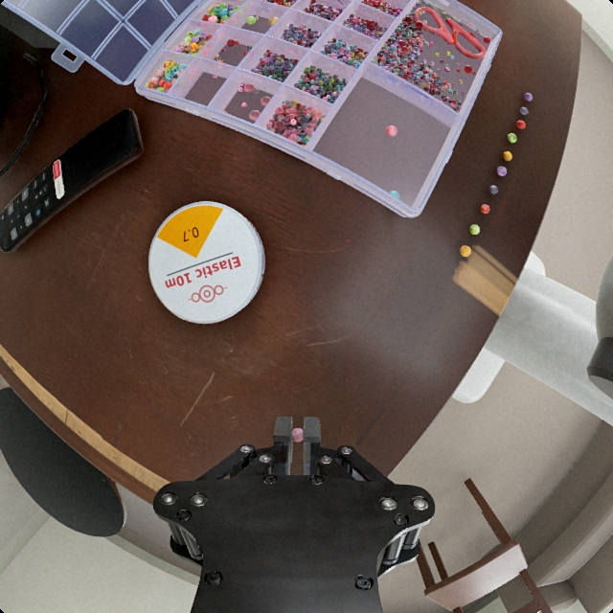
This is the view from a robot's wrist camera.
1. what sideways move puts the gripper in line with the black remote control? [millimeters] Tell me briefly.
Around 175 millimeters left.
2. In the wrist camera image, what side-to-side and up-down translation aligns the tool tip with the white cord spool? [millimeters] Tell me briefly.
42 millimeters left and 87 millimeters up.
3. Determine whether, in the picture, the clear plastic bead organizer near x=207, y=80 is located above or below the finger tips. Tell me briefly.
The clear plastic bead organizer near x=207, y=80 appears above the finger tips in the picture.
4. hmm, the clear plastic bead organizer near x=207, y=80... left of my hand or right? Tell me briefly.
Pretty sure it's left.
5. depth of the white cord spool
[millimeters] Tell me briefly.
Depth: 151 millimeters.
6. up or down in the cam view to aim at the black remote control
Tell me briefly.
Up, in its own frame.
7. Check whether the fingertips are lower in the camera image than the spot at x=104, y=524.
No.
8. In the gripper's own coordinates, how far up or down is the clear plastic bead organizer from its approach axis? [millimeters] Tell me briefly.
Offset is 205 millimeters up.
